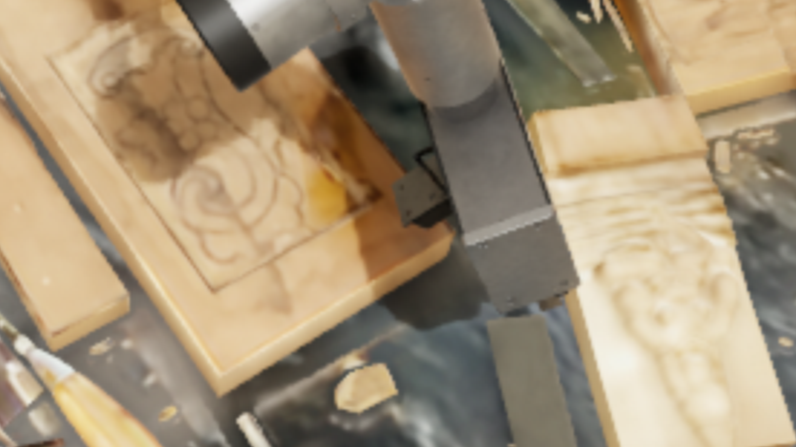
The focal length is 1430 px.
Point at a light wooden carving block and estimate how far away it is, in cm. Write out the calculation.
Location: (699, 405)
Edge pixels: (568, 309), (738, 260)
Apparent size = sqrt((738 - 568)^2 + (309 - 260)^2) = 177 px
True size: about 10.4 cm
Distance from the camera = focal length * true size / apparent size = 1430 * 10.4 / 177 = 84.0 cm
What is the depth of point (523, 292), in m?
0.693
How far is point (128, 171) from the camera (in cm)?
88.0
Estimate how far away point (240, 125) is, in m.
0.891
